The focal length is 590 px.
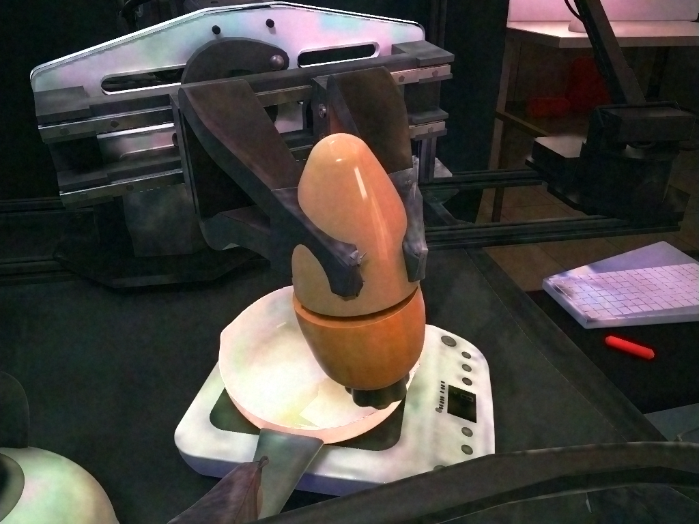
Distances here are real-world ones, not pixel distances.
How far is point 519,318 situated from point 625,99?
1.087ft

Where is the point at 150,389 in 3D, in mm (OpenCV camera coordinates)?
(-141, 90, 419)

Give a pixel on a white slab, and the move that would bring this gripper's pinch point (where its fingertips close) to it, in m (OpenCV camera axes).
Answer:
(593, 288), offset (0.411, 0.003, 0.910)

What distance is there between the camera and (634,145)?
0.65 m

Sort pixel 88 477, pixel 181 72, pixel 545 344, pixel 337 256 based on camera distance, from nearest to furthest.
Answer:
pixel 337 256 < pixel 181 72 < pixel 88 477 < pixel 545 344

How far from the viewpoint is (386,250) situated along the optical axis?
15.0 cm

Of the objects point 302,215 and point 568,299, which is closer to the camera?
point 302,215

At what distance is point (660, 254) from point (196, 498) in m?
1.09

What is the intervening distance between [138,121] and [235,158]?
0.176ft

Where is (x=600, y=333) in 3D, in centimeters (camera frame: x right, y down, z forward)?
(40.1, 11.5, 94.5)

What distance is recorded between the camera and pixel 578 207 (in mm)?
679

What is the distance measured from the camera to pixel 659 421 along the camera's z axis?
2.504ft

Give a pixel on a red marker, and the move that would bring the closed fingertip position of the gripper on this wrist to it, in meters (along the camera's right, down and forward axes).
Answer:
[628, 347], offset (0.405, 0.086, 0.769)

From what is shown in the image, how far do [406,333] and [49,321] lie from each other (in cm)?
42.8

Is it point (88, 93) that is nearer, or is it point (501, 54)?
point (88, 93)

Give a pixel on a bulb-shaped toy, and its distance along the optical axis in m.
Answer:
[368,330], 0.155 m

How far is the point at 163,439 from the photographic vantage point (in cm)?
37.5

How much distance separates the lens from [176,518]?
0.10 metres

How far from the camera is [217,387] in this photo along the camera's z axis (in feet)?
1.21

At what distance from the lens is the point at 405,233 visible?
15.5 cm
